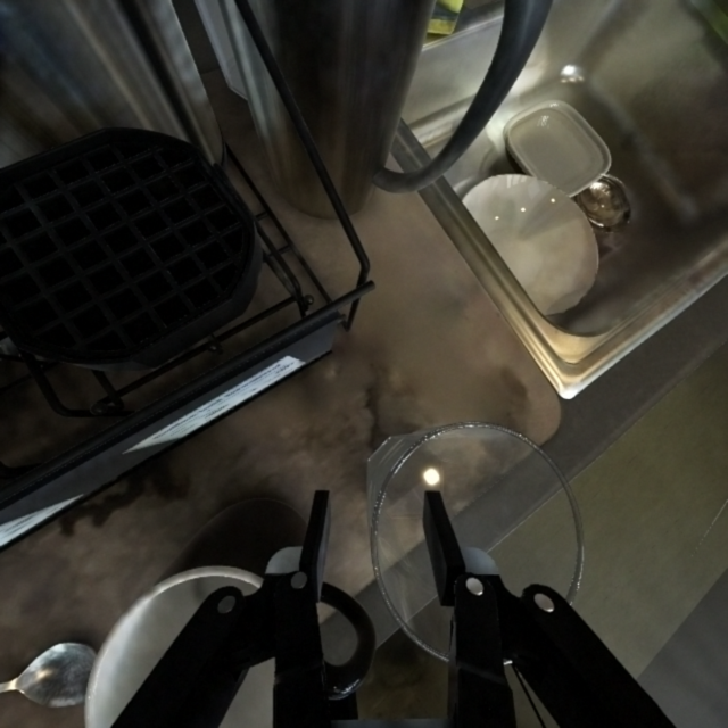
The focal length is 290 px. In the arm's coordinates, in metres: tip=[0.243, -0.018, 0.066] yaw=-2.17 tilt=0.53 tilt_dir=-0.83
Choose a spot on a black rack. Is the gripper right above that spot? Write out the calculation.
Black rack: at (232, 388)
Spot straight below the gripper: (373, 493)
Gap right in the picture ≈ -0.075 m
Gap up in the picture ≈ 0.054 m
Picture right, in the arm's axes = (cos(yaw), sin(yaw)) = (cos(-2.17), sin(-2.17)) = (-0.564, -0.826)
Picture up, in the arm's axes = (-sin(yaw), cos(yaw)) = (0.826, -0.564)
Move = gap right × picture right + gap up × picture up = -0.075 × (-0.564, -0.826) + 0.054 × (0.826, -0.564) = (0.087, 0.031) m
Target = tip + move = (0.243, -0.018) + (0.087, 0.031) = (0.330, 0.013) m
Distance to move = √(0.087² + 0.031²) = 0.092 m
Lined up (within 0.02 m)? 0.092 ≥ 0.02, so no
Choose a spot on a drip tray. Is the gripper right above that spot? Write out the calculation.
Drip tray: at (187, 333)
Spot straight below the gripper: (373, 493)
Gap right in the picture ≈ -0.087 m
Gap up in the picture ≈ 0.076 m
Picture right, in the arm's axes = (cos(yaw), sin(yaw)) = (cos(-2.17), sin(-2.17)) = (-0.564, -0.826)
Picture up, in the arm's axes = (-sin(yaw), cos(yaw)) = (0.826, -0.564)
Move = gap right × picture right + gap up × picture up = -0.087 × (-0.564, -0.826) + 0.076 × (0.826, -0.564) = (0.112, 0.029) m
Target = tip + move = (0.243, -0.018) + (0.112, 0.029) = (0.355, 0.011) m
Distance to move = √(0.112² + 0.029²) = 0.116 m
Lined up (within 0.02 m)? 0.116 ≥ 0.02, so no
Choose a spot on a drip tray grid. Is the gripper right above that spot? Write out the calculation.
Drip tray grid: at (49, 294)
Spot straight below the gripper: (373, 493)
Gap right in the picture ≈ -0.141 m
Gap up in the picture ≈ 0.091 m
Picture right, in the arm's axes = (cos(yaw), sin(yaw)) = (cos(-2.17), sin(-2.17)) = (-0.564, -0.826)
Picture up, in the arm's axes = (-sin(yaw), cos(yaw)) = (0.826, -0.564)
Move = gap right × picture right + gap up × picture up = -0.141 × (-0.564, -0.826) + 0.091 × (0.826, -0.564) = (0.155, 0.065) m
Target = tip + move = (0.243, -0.018) + (0.155, 0.065) = (0.398, 0.047) m
Distance to move = √(0.155² + 0.065²) = 0.168 m
Lined up (within 0.02 m)? 0.168 ≥ 0.02, so no
